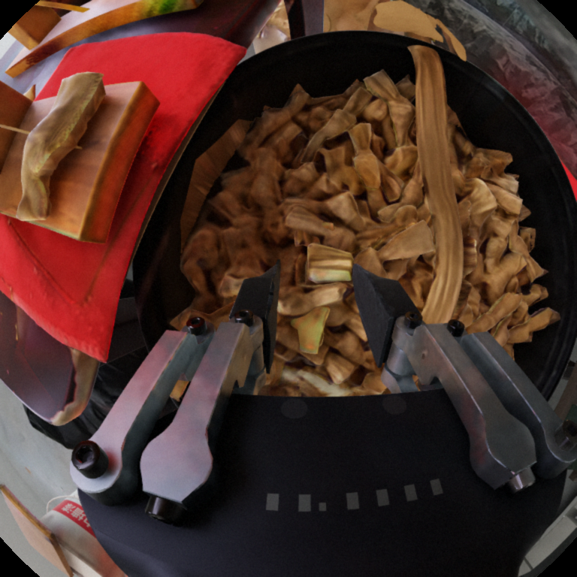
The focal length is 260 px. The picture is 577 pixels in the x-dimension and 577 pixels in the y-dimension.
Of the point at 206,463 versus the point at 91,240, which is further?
the point at 91,240

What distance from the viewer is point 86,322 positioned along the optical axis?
0.276 feet

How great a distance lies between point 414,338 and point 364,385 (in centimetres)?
12.2

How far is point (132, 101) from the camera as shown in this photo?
2.45 inches

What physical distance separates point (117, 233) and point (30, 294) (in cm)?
6.1

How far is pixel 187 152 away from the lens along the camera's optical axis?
5.25 inches

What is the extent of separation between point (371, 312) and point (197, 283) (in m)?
0.116

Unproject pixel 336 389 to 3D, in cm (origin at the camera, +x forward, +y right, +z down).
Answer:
(18.3, 3.6, 7.5)

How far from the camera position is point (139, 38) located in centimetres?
7.4

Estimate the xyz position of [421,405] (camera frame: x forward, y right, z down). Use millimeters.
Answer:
(44, 26, 23)

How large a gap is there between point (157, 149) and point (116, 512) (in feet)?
0.354

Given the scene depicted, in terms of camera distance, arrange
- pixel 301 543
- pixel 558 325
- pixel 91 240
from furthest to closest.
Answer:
pixel 558 325, pixel 91 240, pixel 301 543

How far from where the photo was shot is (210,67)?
8.0 centimetres

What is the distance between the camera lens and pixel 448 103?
0.506ft

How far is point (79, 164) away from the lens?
6.3 centimetres

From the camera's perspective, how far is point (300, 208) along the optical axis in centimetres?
15.4

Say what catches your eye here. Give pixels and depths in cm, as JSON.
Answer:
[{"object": "crumpled beige strip", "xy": [63, 116], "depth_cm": 4.9}]

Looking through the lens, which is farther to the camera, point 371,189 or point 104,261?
point 371,189
